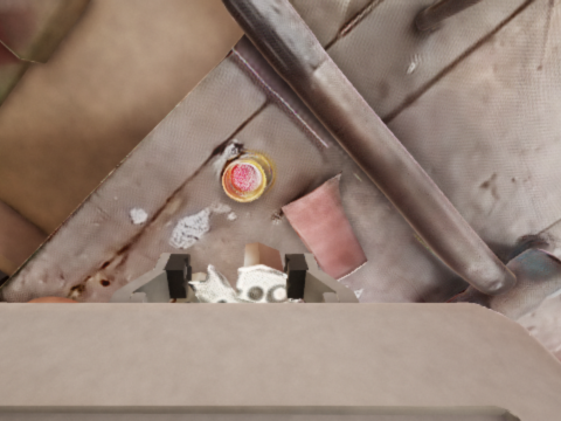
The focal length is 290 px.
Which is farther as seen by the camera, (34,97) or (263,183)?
(34,97)

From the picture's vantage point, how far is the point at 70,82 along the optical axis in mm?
273

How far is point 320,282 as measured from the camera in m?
0.132

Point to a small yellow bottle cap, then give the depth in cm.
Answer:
[248, 183], 22.2 cm

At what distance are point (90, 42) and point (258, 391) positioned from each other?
339 millimetres

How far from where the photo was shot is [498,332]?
0.102 meters

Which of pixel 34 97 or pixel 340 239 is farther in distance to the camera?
pixel 34 97

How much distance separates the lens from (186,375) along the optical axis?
77mm

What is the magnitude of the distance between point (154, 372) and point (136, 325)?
0.019m

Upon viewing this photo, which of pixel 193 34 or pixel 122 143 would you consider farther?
pixel 122 143

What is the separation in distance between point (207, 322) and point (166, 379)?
2.1 cm

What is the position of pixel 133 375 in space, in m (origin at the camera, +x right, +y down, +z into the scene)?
(-0.041, 0.046, 0.075)

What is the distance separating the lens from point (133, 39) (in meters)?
0.269

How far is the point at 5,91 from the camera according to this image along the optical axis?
0.857 feet

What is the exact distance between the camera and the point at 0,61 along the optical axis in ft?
0.821

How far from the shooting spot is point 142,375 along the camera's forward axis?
7.5cm

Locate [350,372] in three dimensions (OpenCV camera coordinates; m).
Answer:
(0.019, 0.045, 0.083)

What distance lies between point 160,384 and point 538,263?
29.0cm

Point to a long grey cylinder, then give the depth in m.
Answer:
[365, 136], 0.197 m
